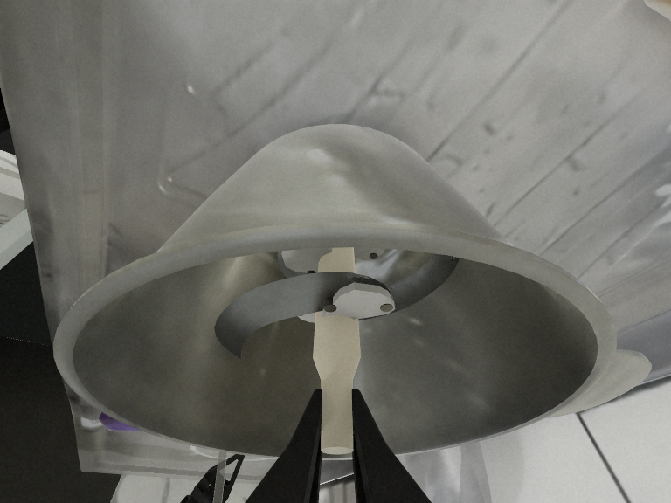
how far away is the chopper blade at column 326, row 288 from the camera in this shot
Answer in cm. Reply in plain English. Close to 12.8 centimetres.
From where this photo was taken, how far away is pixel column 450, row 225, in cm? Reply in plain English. Estimated at 7.0 centimetres.
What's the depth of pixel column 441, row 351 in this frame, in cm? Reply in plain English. Its depth is about 18.1 centimetres.
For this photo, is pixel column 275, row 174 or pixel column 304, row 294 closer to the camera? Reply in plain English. Pixel column 275, row 174 is closer.
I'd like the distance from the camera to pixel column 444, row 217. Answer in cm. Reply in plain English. Roughly 7.3 centimetres from the viewpoint.
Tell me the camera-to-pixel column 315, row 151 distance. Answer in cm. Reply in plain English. Pixel column 315, row 151 sits about 10.5 centimetres away.
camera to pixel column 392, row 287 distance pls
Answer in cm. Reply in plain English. I'd say 16.2 centimetres.
